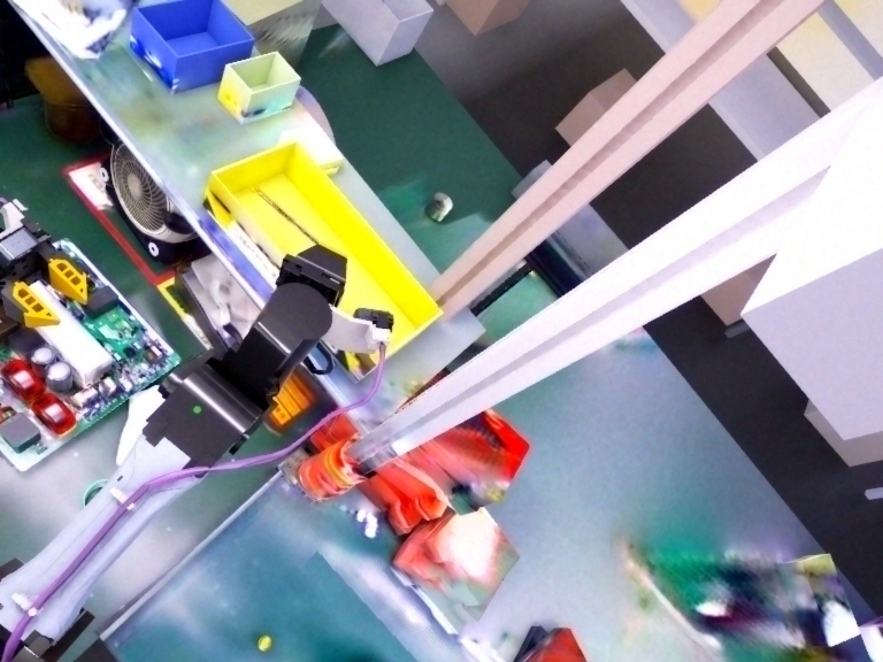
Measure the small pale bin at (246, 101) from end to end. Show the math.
Actual size ~ 12.2 cm
Edge pixels: (219, 99), (297, 73)
Size in pixels = sqrt((297 - 219)**2 + (99 - 73)**2) = 82 px
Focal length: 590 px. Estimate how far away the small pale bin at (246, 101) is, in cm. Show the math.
Distance from the camera = focal length * actual size / size in pixels = 590 * 12.2 / 82 = 87.8 cm
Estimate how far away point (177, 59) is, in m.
0.791
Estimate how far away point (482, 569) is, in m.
1.023
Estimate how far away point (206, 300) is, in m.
1.074
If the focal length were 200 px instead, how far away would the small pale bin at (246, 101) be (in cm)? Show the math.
Distance from the camera = focal length * actual size / size in pixels = 200 * 12.2 / 82 = 29.8 cm
